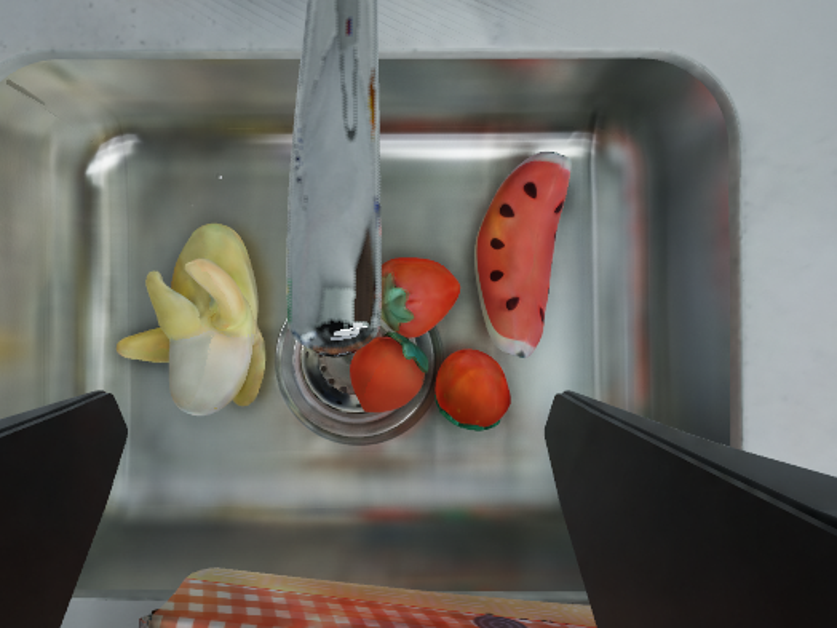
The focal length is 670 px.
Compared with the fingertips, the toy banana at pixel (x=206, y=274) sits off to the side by 0.088 metres left.
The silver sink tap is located 0.083 metres from the end effector's fingertips.
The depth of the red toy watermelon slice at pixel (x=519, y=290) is 0.423 metres.
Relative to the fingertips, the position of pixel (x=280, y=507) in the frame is lower.
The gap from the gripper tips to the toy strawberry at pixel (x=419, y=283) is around 0.320 metres.
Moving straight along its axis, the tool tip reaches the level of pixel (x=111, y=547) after 0.115 metres.
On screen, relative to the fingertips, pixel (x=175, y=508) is lower.
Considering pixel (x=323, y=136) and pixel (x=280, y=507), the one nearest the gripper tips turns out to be pixel (x=323, y=136).
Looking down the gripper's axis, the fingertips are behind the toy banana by 0.224 metres.
